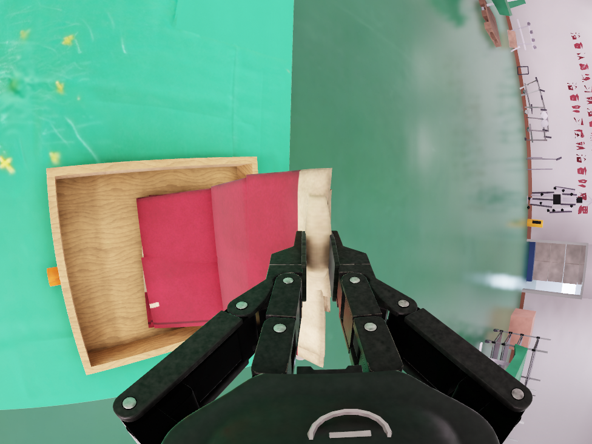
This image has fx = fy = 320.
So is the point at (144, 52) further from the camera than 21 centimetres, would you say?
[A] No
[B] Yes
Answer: [B] Yes
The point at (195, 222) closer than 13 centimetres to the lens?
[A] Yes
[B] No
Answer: [B] No
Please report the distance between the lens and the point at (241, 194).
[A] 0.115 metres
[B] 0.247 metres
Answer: [B] 0.247 metres
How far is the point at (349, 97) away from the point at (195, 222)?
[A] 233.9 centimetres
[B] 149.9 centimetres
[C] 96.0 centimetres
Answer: [B] 149.9 centimetres
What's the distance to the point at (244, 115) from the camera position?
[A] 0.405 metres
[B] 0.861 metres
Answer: [A] 0.405 metres
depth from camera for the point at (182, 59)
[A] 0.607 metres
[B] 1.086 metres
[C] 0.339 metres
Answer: [C] 0.339 metres
